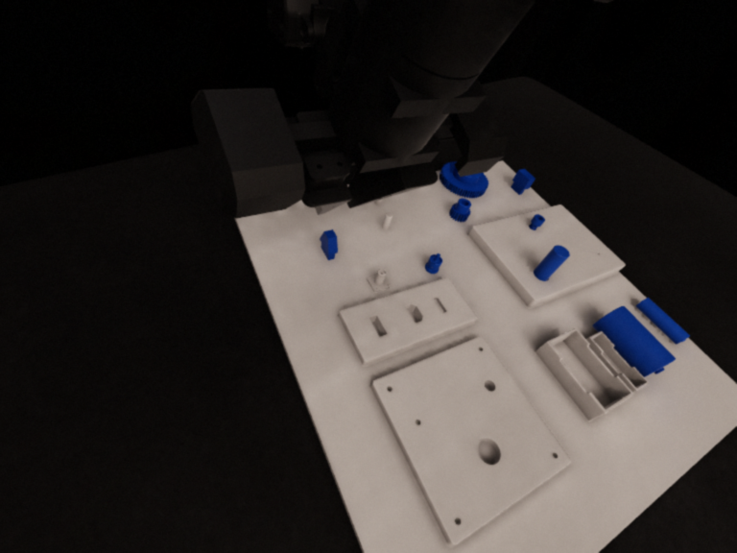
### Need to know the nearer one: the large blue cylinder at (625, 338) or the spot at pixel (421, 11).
spot at pixel (421, 11)

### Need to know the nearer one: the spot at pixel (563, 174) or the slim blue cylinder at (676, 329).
slim blue cylinder at (676, 329)

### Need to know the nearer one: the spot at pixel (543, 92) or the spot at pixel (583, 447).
spot at pixel (583, 447)

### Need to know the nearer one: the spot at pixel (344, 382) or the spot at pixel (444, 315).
spot at pixel (344, 382)

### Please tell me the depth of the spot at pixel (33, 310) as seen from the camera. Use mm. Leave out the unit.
266

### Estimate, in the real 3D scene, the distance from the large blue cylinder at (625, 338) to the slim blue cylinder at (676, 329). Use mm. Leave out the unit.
84

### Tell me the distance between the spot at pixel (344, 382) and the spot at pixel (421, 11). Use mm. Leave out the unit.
229

